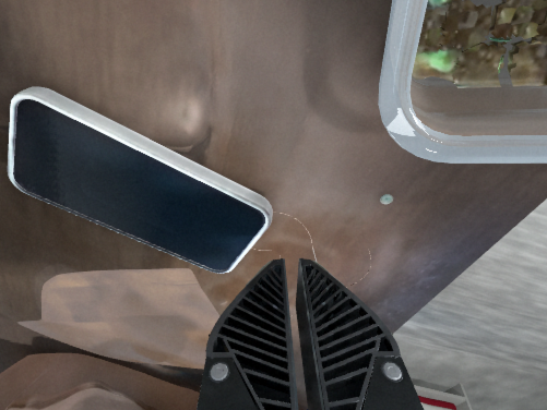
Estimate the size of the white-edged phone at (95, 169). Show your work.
Actual size ≈ 15.9 cm
Edges: (10, 127), (251, 247)
Size in the image = √((251 − 10)² + (247 − 127)²) = 269 px
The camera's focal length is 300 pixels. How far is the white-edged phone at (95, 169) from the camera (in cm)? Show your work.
Distance from the camera = focal length × actual size / size in the image = 300 × 15.9 / 269 = 17.7 cm
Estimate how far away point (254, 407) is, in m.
0.071
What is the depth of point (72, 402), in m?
0.299
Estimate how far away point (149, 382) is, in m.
0.363
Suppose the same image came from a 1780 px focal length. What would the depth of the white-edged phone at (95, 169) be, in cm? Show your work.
Distance from the camera = focal length × actual size / size in the image = 1780 × 15.9 / 269 = 105.2 cm
